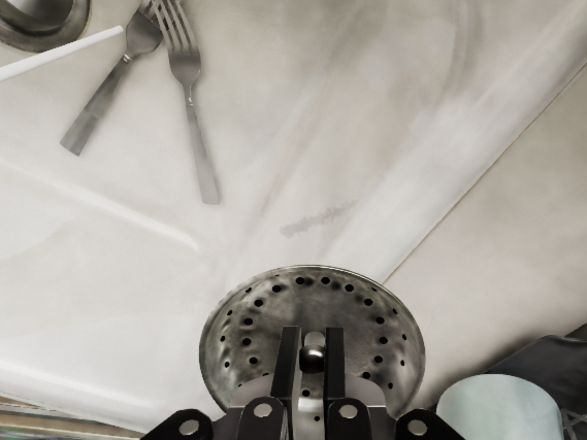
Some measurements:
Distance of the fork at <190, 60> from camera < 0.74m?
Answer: Yes.
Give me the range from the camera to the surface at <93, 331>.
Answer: 0.373m.
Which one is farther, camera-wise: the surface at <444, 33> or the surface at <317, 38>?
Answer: The surface at <317, 38>.
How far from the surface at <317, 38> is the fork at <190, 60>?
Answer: 0.110m.
